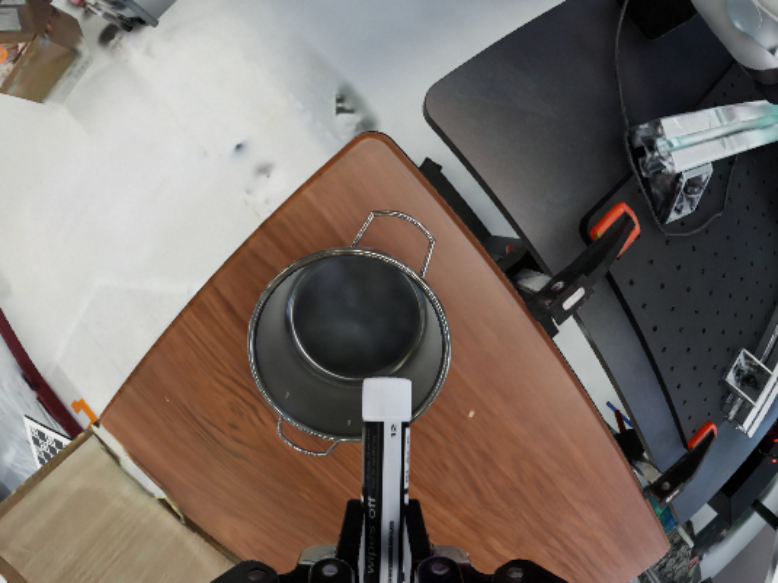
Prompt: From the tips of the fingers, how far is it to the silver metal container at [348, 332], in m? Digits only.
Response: 0.126

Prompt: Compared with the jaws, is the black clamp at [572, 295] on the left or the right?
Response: right

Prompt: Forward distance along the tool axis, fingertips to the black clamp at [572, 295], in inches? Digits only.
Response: 3.3

